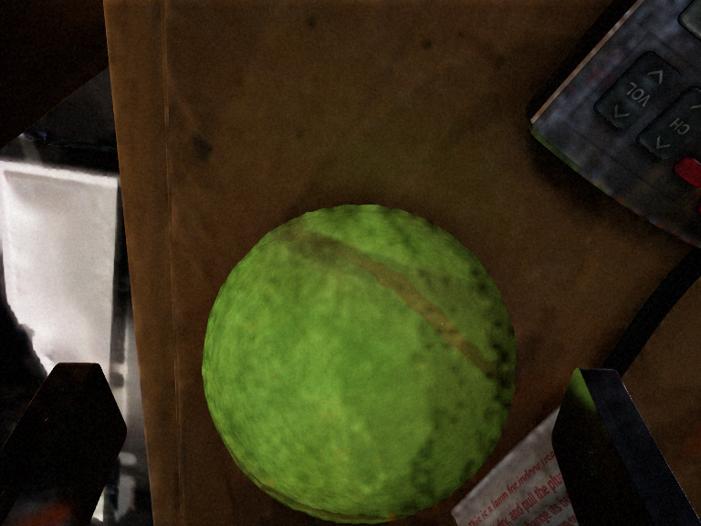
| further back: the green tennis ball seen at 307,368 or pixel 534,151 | Pixel 534,151. |
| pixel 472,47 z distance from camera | 0.103 m. |
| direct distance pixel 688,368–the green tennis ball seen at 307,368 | 0.128 m. |
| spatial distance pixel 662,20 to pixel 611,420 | 0.065 m. |
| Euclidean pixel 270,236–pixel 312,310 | 0.024 m. |
